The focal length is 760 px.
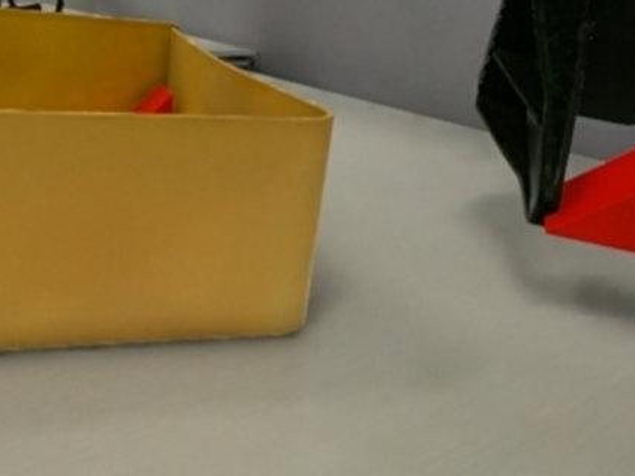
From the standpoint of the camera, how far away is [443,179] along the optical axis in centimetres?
40.1

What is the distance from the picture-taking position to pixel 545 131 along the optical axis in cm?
25.0

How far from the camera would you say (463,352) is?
0.223 meters

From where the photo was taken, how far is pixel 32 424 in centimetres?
16.0

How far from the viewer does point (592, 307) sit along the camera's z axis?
26.7 centimetres

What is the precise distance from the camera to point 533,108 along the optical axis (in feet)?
0.864

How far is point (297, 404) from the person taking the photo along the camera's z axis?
0.184 metres

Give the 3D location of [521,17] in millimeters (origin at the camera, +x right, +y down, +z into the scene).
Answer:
(71, -79, 285)

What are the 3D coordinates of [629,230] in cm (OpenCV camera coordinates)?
(8.9, -0.2, 23.7)

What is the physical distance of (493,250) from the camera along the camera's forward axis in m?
0.308

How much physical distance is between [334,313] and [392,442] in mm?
64

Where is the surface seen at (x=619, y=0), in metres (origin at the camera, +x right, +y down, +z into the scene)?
(0.103, -0.082, 0.283)

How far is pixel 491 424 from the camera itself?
189 millimetres
